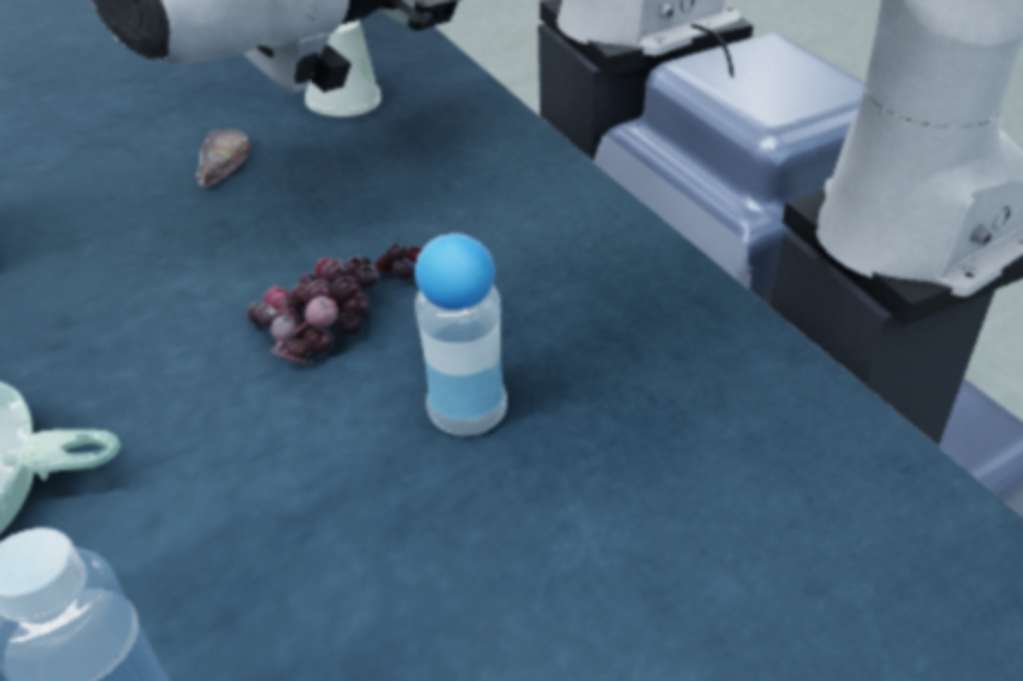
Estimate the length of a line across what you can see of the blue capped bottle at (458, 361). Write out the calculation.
Physical size ≈ 5.0 cm
Opposite edges: (426, 364), (500, 358)
Size in pixels = √((500 - 426)² + (364 - 358)²) = 74 px
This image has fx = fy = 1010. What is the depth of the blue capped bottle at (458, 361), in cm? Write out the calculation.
Distance = focal length × physical size / size in pixels = 1010 × 5.0 / 74 = 68.2 cm
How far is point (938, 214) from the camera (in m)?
0.815
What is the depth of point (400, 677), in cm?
57.7
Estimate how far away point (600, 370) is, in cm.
77.8
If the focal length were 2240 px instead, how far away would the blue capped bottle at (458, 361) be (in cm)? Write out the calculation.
Distance = focal length × physical size / size in pixels = 2240 × 5.0 / 74 = 151.4 cm
